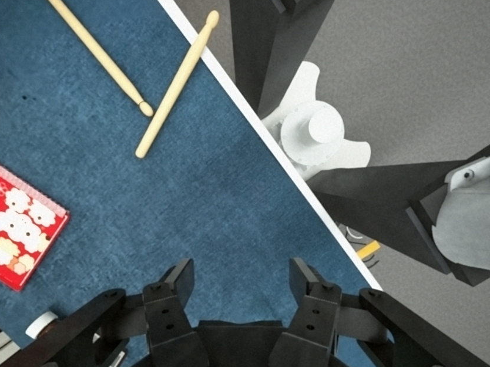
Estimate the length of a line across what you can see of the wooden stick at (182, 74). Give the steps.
True size ≈ 23.5 cm
Opposite edges: (137, 156), (217, 12)
Size in the image = sqrt((217 - 137)^2 + (156 - 12)^2) = 165 px
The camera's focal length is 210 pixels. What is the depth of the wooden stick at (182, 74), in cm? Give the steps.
Distance from the camera = focal length * true size / size in the image = 210 * 23.5 / 165 = 29.9 cm
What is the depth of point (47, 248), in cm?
36.7
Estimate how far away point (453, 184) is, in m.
0.31
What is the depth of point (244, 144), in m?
0.34
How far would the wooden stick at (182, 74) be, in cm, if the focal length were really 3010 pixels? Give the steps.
Distance from the camera = focal length * true size / size in the image = 3010 * 23.5 / 165 = 428.7 cm
